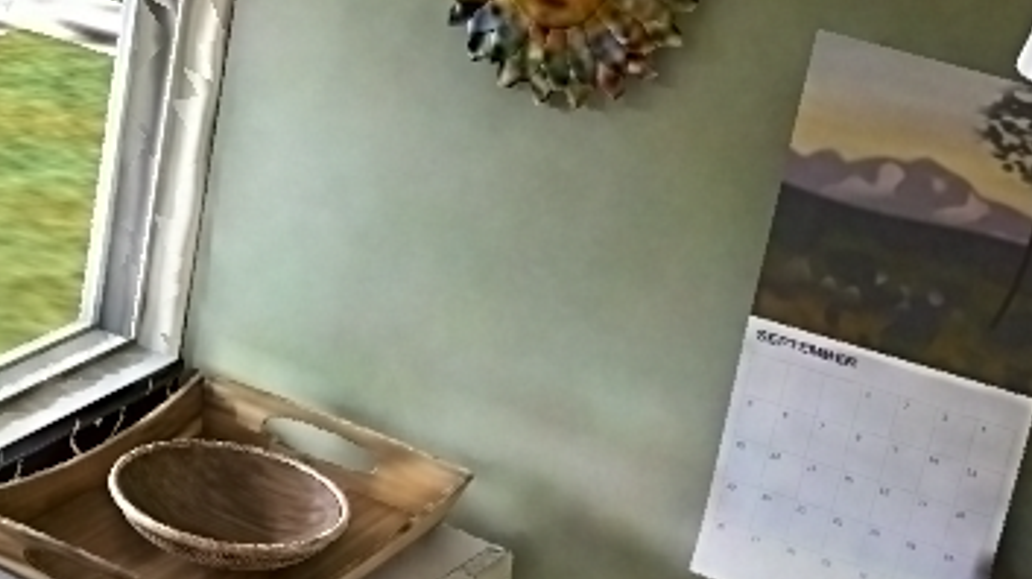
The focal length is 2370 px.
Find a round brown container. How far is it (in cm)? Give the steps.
Position in the image: (287, 498)
Edges: (108, 481), (344, 528)
Size in pixels = √((344 - 108)² + (528 - 481)²) = 241 px
Actual size ≈ 24.7 cm
Distance from the camera = focal length × actual size / size in pixels = 2370 × 24.7 / 241 = 242.9 cm
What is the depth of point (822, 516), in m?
2.52
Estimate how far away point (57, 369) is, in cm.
280.8
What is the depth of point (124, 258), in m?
2.91
